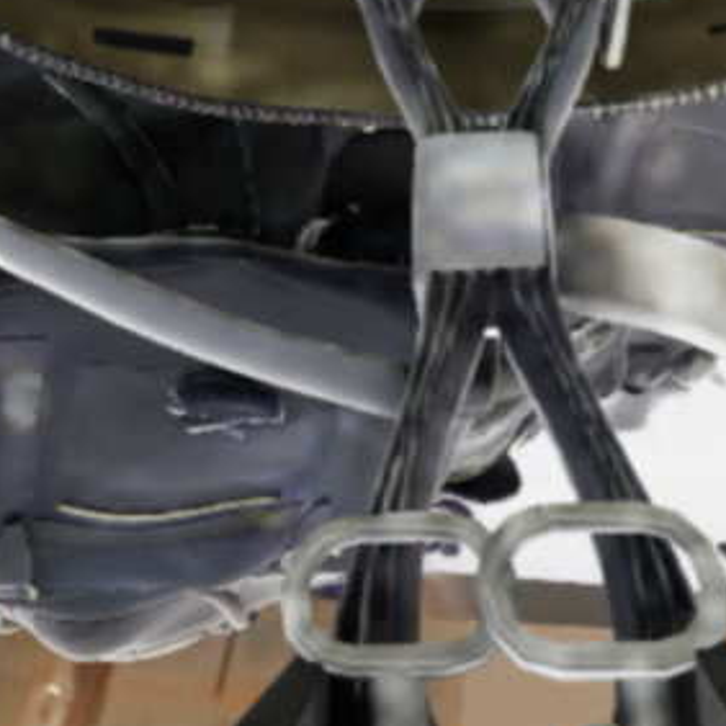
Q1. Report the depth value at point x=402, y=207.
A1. 45 centimeters from the camera.

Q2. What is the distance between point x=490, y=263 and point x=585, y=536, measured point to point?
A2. The distance is about 119 centimeters.

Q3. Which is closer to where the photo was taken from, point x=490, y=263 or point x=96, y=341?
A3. Point x=490, y=263 is in front.

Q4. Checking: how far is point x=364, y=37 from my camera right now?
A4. Roughly 22 centimeters.

